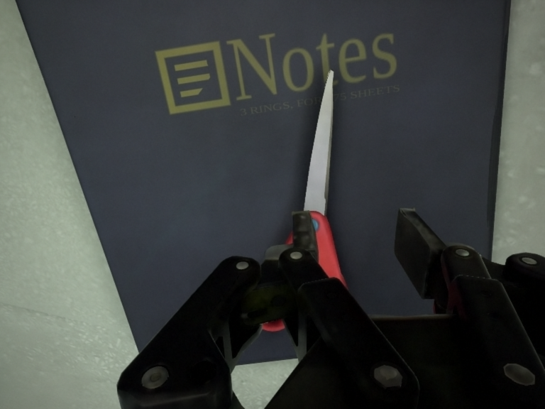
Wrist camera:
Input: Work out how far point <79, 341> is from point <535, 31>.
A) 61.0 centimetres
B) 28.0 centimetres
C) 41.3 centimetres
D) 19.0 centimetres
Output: C
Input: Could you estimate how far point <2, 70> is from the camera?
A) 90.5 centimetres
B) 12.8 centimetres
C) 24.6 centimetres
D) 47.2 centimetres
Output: C
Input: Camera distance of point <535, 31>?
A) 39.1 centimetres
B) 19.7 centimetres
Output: B
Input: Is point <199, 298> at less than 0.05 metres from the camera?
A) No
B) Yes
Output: A
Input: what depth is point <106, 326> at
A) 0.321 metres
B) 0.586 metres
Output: A
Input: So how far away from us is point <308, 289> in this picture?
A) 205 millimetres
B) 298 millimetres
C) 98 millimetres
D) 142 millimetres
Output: C
